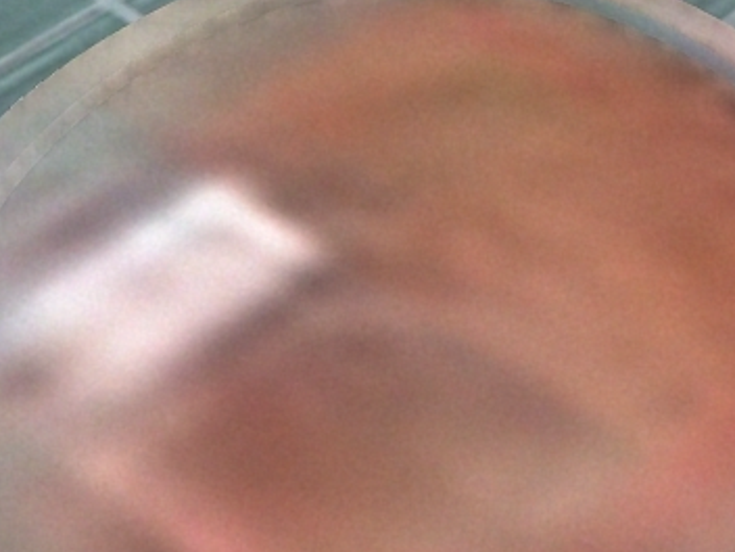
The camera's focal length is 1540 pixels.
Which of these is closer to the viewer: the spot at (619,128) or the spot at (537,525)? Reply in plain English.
Closer: the spot at (537,525)
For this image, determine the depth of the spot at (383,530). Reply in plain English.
That's 10.6 centimetres.
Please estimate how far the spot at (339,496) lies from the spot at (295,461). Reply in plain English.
Close to 0.4 centimetres.
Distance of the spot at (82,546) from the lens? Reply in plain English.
It's about 10.5 centimetres away.
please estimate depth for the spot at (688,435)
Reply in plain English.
About 11.1 centimetres from the camera.
